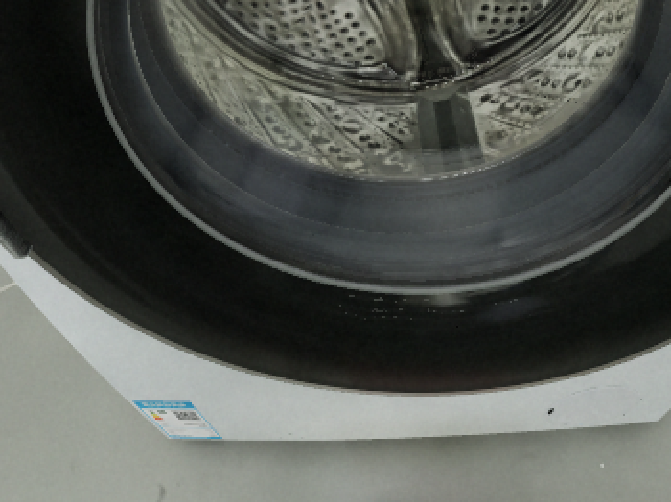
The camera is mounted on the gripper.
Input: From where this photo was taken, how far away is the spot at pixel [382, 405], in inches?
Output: 19.7 in
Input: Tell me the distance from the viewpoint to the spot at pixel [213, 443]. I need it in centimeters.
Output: 63.0 cm
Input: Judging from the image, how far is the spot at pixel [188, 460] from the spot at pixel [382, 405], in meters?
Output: 0.280 m
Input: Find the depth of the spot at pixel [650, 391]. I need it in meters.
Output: 0.476 m
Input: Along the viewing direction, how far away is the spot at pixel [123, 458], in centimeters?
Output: 62.8 cm
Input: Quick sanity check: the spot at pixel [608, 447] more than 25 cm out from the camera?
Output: yes
